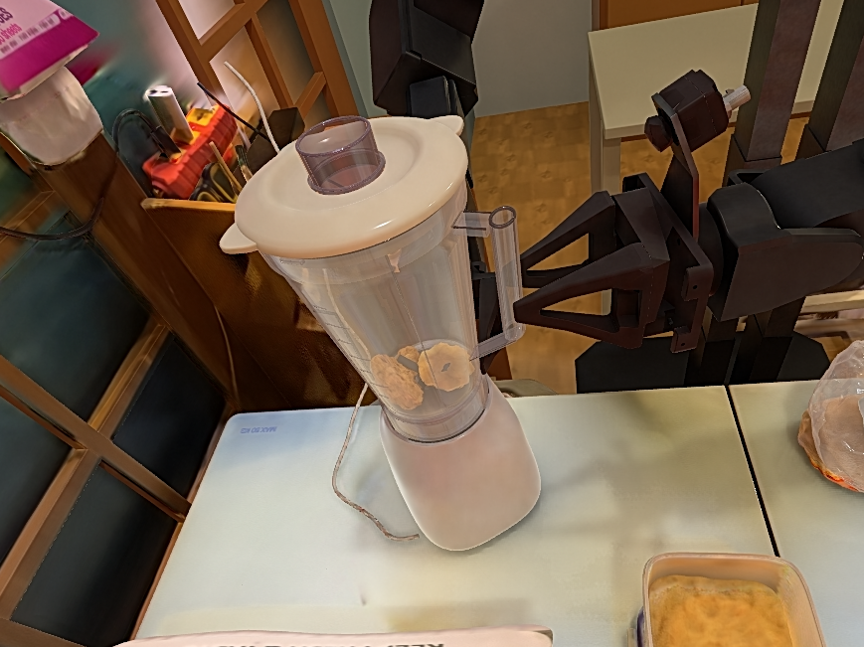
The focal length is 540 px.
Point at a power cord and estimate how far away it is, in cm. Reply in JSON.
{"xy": [338, 493], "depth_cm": 61.4}
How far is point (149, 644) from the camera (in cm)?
41.0
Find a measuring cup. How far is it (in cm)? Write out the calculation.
Location: (329, 149)
Opposite edges: (305, 168), (375, 142)
Size in pixels = √((375 - 305)² + (168 - 142)²) = 75 px
Real size ≈ 4.1 cm
Depth = focal length · real size / size in pixels = 540 · 4.1 / 75 = 29.5 cm
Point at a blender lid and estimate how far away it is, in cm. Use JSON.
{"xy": [325, 231], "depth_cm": 26.8}
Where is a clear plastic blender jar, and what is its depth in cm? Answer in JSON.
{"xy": [415, 279], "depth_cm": 30.4}
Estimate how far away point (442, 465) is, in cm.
45.0
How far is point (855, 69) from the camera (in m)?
0.607
